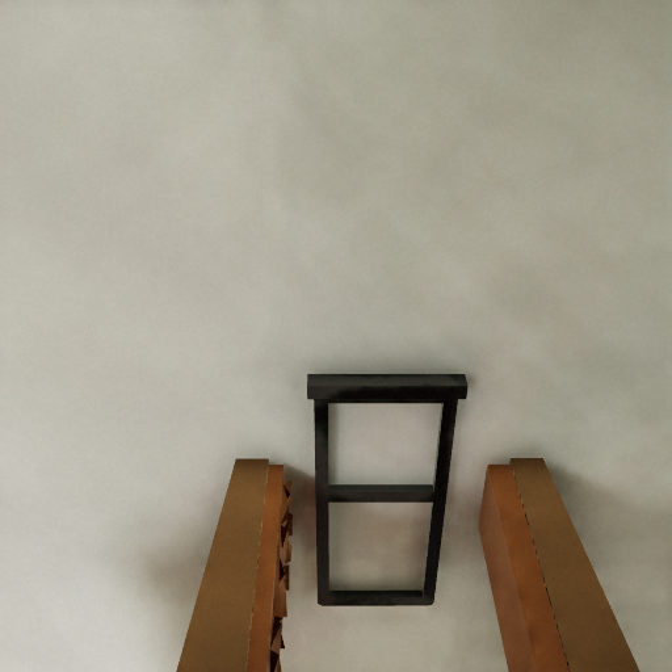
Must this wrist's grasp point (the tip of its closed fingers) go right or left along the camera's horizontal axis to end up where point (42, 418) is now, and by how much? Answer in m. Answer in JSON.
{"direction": "left", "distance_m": 0.044}

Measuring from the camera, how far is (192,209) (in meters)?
0.079

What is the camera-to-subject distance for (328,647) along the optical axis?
121mm

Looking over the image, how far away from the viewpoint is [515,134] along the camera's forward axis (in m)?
0.075

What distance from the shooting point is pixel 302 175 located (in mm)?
76

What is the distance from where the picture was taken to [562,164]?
0.076m

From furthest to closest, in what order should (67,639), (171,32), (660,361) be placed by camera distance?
(67,639) > (660,361) > (171,32)

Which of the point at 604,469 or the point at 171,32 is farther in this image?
the point at 604,469

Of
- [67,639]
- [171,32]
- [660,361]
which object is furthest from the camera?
[67,639]

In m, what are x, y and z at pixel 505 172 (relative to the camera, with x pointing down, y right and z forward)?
(-0.017, 0.017, 0.077)

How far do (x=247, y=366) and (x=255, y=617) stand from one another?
0.028m

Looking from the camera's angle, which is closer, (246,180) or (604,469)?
(246,180)

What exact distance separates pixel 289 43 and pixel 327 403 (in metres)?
0.042

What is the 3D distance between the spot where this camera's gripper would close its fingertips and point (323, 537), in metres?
0.011

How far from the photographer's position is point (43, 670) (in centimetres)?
12.4

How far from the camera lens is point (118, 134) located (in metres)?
0.074

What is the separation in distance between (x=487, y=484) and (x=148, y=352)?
0.154 ft

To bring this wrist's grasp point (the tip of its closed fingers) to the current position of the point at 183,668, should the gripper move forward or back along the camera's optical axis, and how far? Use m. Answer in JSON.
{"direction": "back", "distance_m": 0.029}

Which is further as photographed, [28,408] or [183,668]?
[28,408]

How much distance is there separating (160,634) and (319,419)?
0.053 meters

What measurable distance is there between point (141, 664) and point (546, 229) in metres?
0.096

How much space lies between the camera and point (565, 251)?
0.268 ft

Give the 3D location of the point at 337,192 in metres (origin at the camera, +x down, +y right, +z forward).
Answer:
(-0.015, 0.000, 0.077)

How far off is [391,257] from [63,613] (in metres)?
0.079

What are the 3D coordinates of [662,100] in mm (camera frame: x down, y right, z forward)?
(-23, 32, 73)

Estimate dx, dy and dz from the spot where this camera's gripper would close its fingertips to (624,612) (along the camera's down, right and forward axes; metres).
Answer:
(0.021, 0.038, 0.014)

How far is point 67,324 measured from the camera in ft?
0.285
